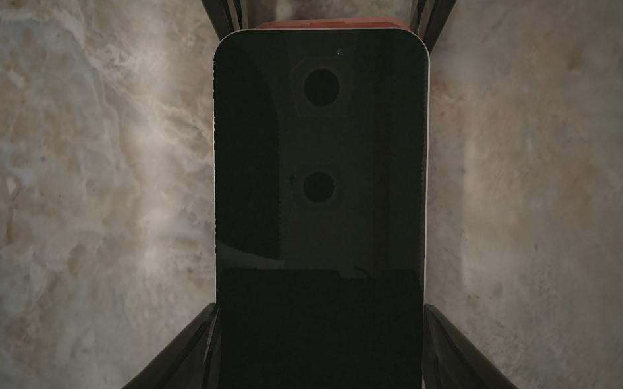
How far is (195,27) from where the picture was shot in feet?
0.449

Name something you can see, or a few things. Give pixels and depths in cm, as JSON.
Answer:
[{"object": "black phone", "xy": [297, 162], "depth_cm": 9.3}]

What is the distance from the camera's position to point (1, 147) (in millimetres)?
142

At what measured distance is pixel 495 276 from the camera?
0.132m

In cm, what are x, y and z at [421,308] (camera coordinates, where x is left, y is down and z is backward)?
(-3.7, 3.9, -9.3)

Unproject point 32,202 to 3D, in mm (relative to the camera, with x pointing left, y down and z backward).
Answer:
(142, 4, -141)

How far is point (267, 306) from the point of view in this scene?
0.311ft

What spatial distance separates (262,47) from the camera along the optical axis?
0.302 feet

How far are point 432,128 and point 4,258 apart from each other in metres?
0.224

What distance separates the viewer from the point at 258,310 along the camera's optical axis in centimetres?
9.5

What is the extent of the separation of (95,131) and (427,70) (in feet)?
0.504

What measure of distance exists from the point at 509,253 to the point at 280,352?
0.372ft

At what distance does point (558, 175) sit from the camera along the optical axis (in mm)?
130

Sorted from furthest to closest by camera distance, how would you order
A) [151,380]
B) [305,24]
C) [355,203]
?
[305,24] → [355,203] → [151,380]

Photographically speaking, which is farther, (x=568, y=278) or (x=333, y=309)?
(x=568, y=278)

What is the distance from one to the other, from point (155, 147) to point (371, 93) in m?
0.108

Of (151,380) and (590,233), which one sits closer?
(151,380)

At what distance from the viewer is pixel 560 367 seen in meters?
0.131
